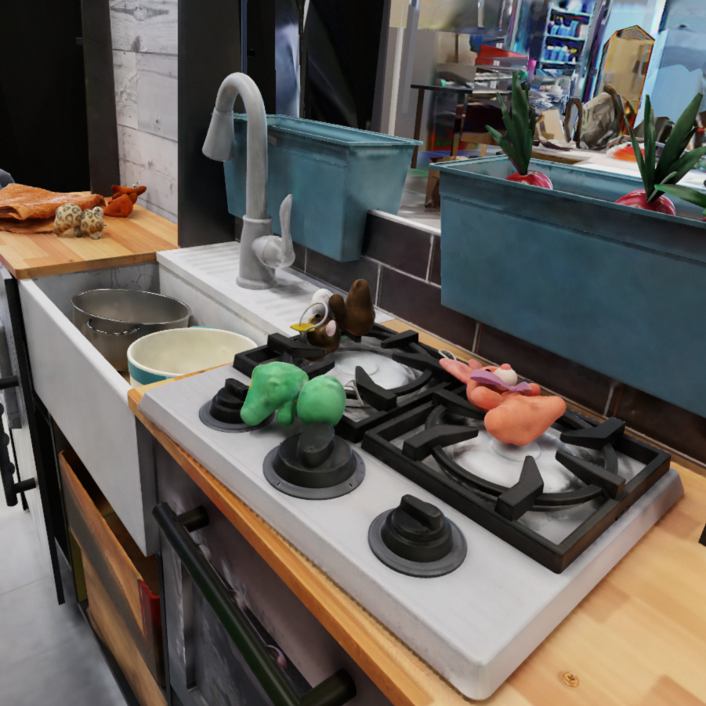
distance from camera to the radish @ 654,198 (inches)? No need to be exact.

15

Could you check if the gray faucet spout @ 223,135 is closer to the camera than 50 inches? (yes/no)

Yes.

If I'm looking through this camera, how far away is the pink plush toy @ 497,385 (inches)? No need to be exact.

15

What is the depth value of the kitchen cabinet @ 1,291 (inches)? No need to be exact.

30

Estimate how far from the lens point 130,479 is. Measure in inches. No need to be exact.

20

